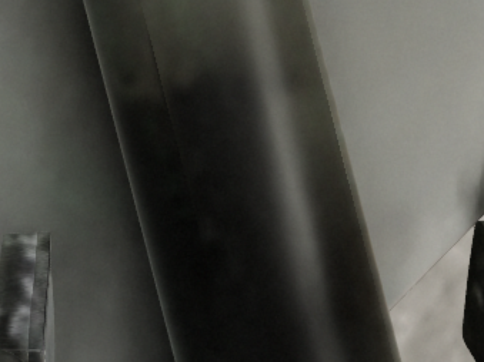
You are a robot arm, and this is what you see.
Compared with the jaws, point (409,247) is off to the right.
To be level with point (409,247), the gripper must still advance 4.4 centimeters.
